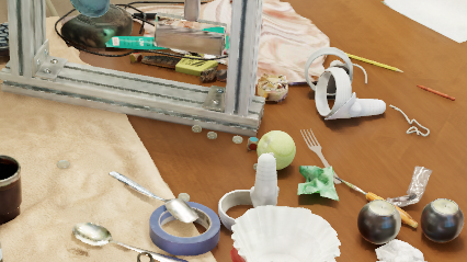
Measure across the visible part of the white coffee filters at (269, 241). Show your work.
Actual span ≈ 15.2 cm
Opposite edges: (232, 238), (337, 247)
Span in pixels = √((337 − 232)² + (247 − 238)²) = 105 px
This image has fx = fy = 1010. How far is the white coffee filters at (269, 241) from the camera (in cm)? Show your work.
Distance = focal length × actual span / span in pixels = 1010 × 15.2 / 105 = 146.2 cm
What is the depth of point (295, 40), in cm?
203.7
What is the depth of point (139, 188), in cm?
161.4
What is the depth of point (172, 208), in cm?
154.8
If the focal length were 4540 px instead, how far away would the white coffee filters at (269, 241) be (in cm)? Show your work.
Distance = focal length × actual span / span in pixels = 4540 × 15.2 / 105 = 657.2 cm
